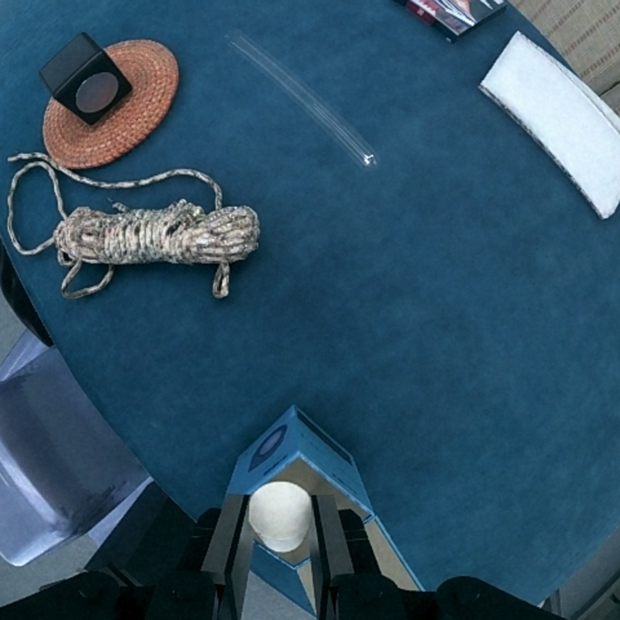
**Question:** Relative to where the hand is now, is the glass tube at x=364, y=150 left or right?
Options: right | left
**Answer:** right

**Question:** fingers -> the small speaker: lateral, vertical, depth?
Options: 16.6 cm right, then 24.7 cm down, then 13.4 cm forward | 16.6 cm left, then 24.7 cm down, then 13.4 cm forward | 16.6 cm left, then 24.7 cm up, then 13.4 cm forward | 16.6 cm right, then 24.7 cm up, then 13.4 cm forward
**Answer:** 16.6 cm left, then 24.7 cm up, then 13.4 cm forward

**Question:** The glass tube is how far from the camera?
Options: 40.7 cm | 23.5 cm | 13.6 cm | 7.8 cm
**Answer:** 23.5 cm

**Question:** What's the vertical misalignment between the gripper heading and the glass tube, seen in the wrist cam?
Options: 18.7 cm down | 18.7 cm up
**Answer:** 18.7 cm up

